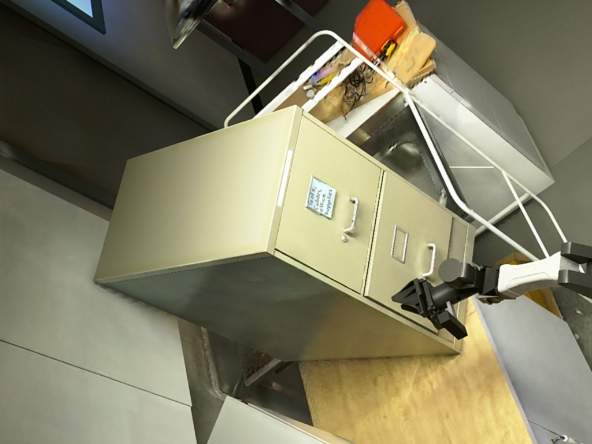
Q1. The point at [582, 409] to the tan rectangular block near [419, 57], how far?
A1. 127 cm or so.

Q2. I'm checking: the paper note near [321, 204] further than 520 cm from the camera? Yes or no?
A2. No.

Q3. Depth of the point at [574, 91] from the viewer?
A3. Roughly 371 cm from the viewpoint.

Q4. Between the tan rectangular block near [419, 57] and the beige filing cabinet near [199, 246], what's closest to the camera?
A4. Going with the beige filing cabinet.

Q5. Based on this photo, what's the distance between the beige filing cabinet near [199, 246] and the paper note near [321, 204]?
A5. roughly 32 cm

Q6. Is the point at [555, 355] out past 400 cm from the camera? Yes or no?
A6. No.

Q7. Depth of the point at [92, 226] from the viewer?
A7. 266 cm or so.

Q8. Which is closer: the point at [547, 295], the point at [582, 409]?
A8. Going with the point at [582, 409].

